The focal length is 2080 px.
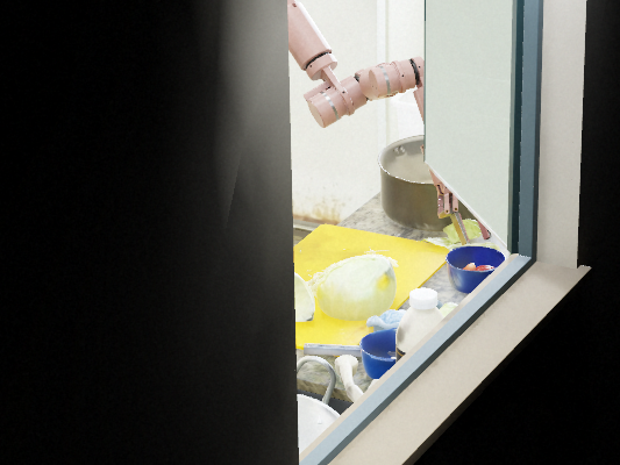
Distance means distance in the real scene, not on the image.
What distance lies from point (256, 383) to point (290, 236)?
17.8 cm

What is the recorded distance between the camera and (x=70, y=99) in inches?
78.78

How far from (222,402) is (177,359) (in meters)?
0.133

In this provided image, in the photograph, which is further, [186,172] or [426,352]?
[426,352]

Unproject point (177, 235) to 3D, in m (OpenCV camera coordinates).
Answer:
(-0.142, 0.003, 2.229)

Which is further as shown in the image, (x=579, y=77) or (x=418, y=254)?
(x=418, y=254)

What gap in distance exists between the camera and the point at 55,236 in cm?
202.1

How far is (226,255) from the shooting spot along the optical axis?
233.4 centimetres

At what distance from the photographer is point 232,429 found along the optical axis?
2.423 meters

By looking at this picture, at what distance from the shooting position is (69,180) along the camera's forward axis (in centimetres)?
202.5

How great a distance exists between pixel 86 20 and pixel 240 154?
366 mm

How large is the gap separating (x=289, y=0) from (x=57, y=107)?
2233 millimetres

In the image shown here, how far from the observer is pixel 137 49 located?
209.2 cm

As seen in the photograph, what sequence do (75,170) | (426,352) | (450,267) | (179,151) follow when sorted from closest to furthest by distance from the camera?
1. (75,170)
2. (179,151)
3. (426,352)
4. (450,267)

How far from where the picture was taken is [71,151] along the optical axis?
2.019 metres

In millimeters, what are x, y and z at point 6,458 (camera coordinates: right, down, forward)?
(-294, 219, 2015)

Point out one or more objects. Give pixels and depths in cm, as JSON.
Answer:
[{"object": "green cabbage leaf", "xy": [449, 230], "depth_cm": 400.4}, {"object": "pale green cabbage wedge", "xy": [348, 283], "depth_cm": 368.6}, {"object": "white tap", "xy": [347, 367], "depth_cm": 328.7}]

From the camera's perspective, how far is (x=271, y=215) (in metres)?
2.414
